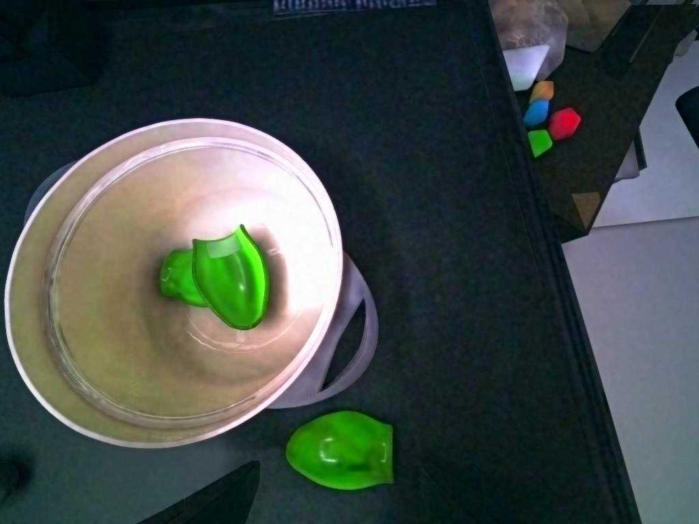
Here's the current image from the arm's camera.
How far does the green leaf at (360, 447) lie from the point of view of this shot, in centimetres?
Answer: 11.7 centimetres from the camera.
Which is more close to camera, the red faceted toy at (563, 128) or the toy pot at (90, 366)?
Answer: The closer one is the toy pot.
